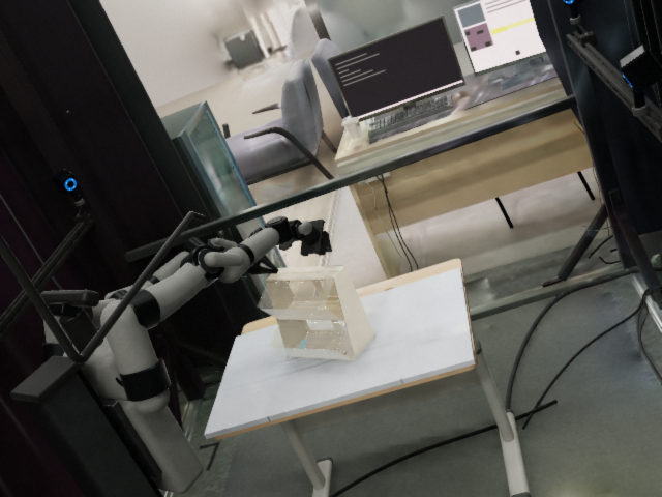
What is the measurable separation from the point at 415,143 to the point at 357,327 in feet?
4.720

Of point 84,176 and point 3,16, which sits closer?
point 3,16

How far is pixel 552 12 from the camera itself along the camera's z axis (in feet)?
9.297

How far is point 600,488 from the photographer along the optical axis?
239.5cm

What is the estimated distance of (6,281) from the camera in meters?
3.027

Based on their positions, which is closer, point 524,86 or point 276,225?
point 276,225

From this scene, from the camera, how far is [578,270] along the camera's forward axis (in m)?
3.462

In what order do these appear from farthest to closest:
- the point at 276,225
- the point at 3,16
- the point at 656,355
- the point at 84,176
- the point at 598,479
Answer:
1. the point at 84,176
2. the point at 3,16
3. the point at 656,355
4. the point at 598,479
5. the point at 276,225

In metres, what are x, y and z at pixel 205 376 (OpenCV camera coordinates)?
(-0.632, 0.643, 3.931)

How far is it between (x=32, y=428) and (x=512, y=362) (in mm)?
1858

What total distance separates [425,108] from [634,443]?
1.790 metres

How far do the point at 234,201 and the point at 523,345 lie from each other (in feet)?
5.373

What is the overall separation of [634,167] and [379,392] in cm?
167.8

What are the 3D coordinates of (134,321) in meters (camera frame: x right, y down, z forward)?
(-0.408, 0.152, 1.625)

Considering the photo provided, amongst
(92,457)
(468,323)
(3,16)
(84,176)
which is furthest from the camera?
(84,176)

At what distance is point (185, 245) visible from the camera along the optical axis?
2.262 meters

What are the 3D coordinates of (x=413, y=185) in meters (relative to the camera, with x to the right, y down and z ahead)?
(0.385, -0.293, 3.659)

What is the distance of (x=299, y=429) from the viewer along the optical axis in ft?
9.059

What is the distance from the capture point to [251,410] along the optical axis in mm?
2239

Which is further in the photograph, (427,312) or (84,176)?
(84,176)

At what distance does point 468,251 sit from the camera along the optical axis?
4.017m

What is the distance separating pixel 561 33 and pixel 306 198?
1170 millimetres

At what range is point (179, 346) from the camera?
361.0 centimetres
